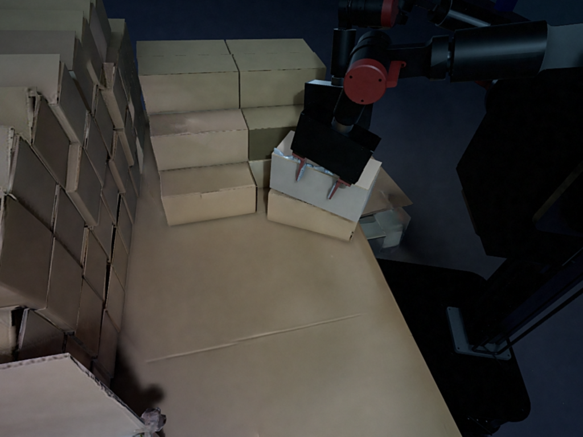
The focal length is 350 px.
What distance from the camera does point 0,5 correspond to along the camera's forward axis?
65.2 cm

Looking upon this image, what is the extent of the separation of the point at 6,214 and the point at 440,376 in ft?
3.98

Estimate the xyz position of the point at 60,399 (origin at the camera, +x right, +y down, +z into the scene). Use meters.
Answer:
(-0.209, 0.164, 0.314)

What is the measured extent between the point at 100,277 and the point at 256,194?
0.39 m

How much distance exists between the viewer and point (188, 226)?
2.772 feet

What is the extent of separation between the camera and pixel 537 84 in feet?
2.08

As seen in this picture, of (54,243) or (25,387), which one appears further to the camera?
(54,243)

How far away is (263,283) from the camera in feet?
2.48

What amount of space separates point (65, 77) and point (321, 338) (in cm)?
61.9

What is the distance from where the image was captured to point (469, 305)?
1216mm

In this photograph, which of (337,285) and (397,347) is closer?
(397,347)

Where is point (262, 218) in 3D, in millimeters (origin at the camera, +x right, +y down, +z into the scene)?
(-75, -1, 886)

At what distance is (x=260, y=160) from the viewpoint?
893mm

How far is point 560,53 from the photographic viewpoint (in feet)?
1.26

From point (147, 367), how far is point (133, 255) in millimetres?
259

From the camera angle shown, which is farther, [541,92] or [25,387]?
[541,92]

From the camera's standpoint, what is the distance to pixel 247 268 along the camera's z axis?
777mm
